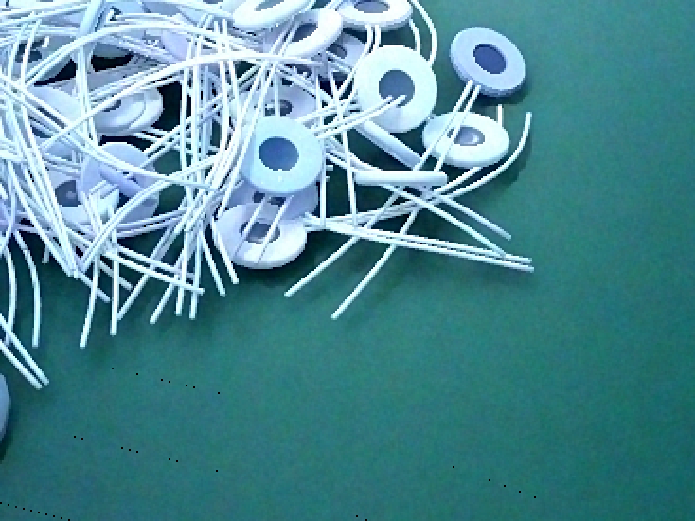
Looking at this photo, what's the depth of the spot at [332, 269]?
A) 0.687 meters
B) 0.390 meters
C) 1.208 meters
-> B
Looking at this photo, what's the depth of the ring at [252, 16]?
A) 0.613 meters
B) 0.282 meters
C) 0.416 meters
-> C
Looking at this photo, what's the depth of the spot at [627, 275]?
A) 1.430 meters
B) 0.396 meters
C) 2.718 meters
D) 0.753 meters
-> B
Looking at this photo, what's the depth of the spot at [610, 2]?
A) 1.003 meters
B) 0.481 meters
-> B
